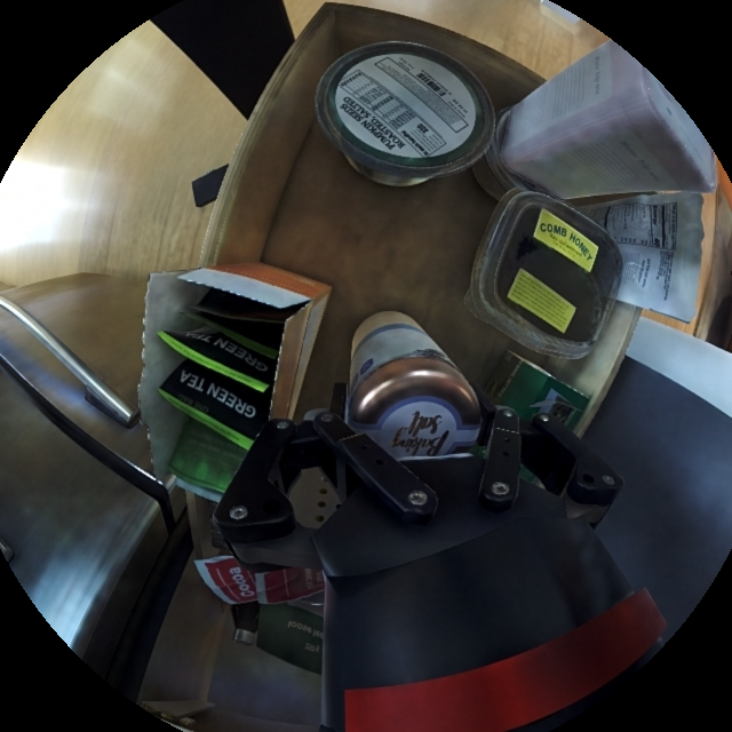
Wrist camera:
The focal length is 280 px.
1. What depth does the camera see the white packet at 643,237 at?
About 13.5 cm.
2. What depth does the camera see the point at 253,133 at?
About 11.7 cm.
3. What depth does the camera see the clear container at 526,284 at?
About 17.5 cm.
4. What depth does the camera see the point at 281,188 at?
About 19.8 cm.
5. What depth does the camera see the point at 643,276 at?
About 14.6 cm.
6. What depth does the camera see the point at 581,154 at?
About 8.4 cm.
